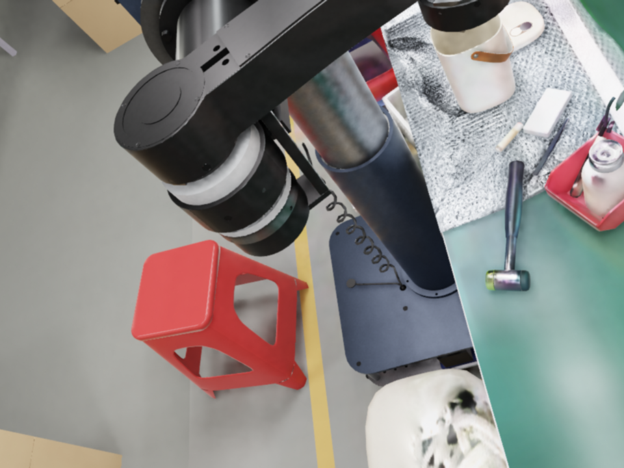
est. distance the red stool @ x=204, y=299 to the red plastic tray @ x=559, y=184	0.968 metres
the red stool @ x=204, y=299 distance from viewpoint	1.500 metres
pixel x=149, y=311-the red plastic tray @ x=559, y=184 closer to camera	the red plastic tray @ x=559, y=184
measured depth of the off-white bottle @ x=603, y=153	0.745 metres
